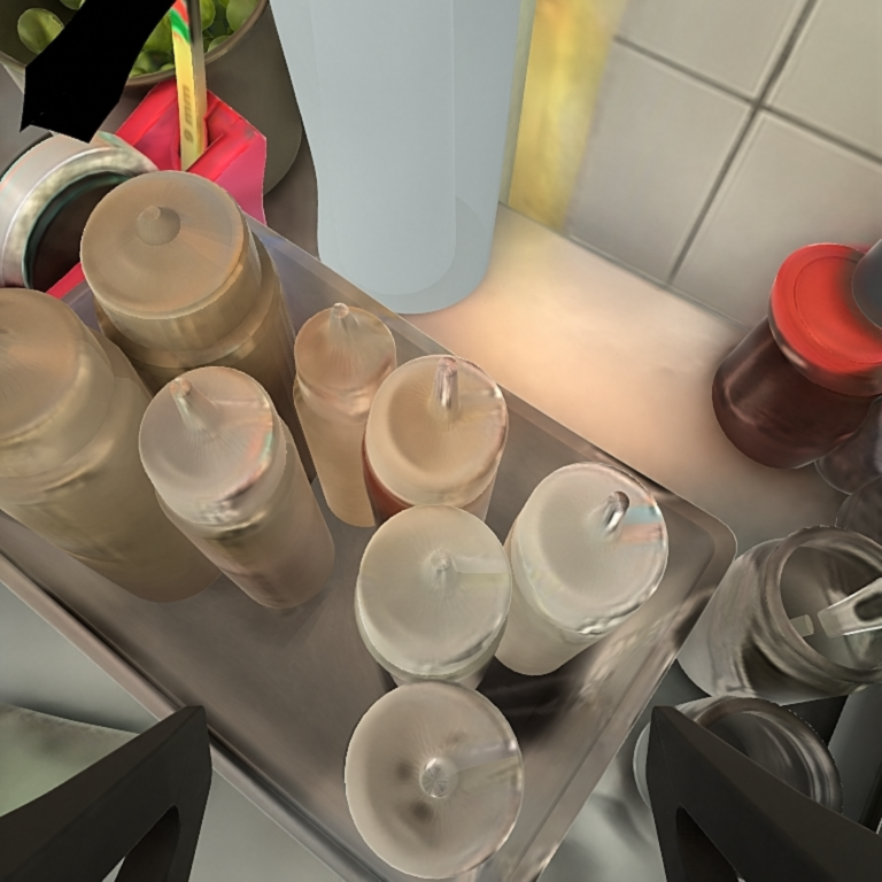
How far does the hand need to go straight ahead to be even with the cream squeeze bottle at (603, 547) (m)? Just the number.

0.099

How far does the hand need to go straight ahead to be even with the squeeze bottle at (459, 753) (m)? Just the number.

0.061

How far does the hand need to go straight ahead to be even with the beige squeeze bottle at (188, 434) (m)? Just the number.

0.120

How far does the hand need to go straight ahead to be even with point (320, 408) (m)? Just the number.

0.169

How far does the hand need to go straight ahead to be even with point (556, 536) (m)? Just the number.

0.107

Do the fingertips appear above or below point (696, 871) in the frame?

above

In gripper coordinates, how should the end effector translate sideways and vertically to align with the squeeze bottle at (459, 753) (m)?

right: 0.007 and down: 0.058

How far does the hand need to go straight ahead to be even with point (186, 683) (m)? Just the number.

0.140

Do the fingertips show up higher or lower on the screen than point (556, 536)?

lower

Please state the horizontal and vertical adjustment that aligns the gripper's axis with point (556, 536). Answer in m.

right: 0.037 and down: 0.019

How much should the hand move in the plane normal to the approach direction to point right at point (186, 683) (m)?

left: 0.093 and down: 0.096

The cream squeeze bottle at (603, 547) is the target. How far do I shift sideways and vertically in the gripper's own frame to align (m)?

right: 0.049 and down: 0.018

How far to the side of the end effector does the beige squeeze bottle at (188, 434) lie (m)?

left: 0.074

